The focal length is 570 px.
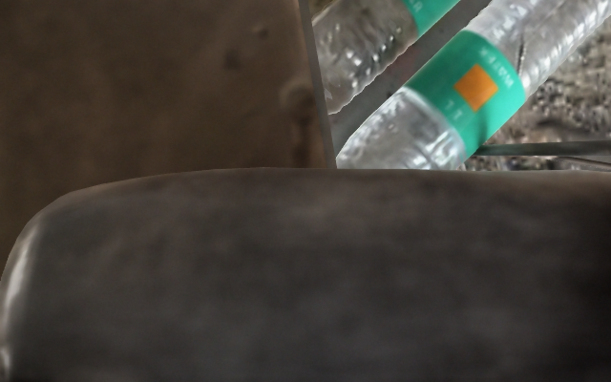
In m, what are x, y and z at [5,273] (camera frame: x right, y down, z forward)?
(-0.035, 0.010, 0.066)

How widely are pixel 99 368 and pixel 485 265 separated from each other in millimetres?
42

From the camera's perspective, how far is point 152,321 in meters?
0.060

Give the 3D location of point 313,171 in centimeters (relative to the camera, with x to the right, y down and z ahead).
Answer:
(0.1, -0.2, 6.6)

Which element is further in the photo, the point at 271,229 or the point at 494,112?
the point at 494,112

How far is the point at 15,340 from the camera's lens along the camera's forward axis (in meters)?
0.063

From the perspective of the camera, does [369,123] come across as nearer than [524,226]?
No

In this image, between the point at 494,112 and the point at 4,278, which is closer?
the point at 4,278

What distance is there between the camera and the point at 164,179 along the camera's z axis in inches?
2.64

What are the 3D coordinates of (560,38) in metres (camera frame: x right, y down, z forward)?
(0.190, -0.113, 0.425)

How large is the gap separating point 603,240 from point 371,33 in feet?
1.215

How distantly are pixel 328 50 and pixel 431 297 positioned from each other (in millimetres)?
365

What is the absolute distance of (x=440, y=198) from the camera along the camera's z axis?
6.2 cm

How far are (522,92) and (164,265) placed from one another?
1.333ft

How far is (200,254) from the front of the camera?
0.060 meters

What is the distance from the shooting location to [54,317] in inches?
2.45

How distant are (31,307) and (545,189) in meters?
0.059

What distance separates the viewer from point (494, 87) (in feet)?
1.326

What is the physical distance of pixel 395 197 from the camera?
0.061 m

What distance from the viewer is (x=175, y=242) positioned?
6.1 centimetres
